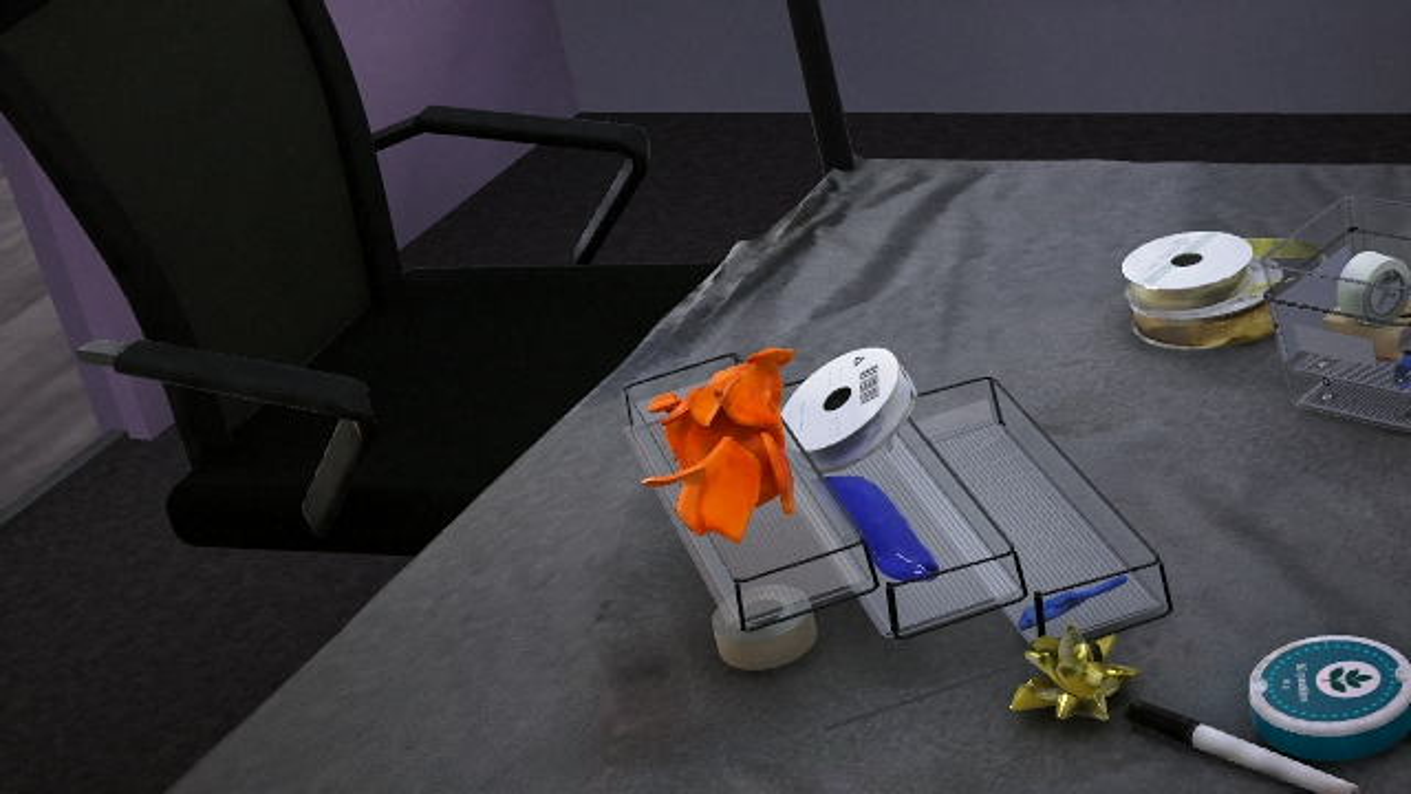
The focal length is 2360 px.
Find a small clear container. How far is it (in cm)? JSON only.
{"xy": [1334, 347], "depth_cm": 134.8}
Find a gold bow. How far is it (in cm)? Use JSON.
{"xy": [1096, 680], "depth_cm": 116.3}
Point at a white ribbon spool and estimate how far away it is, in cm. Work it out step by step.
Position in the image: (1191, 287)
Edge pixels: (1124, 273), (1254, 273)
Size in the image = 1254 - 1124 = 130 px
Physical size: about 8.5 cm
Distance from the camera = focal length * physical size / size in the image = 2360 * 8.5 / 130 = 154.3 cm
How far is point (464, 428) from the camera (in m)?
2.217
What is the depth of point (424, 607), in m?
1.414
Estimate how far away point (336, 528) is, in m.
2.158
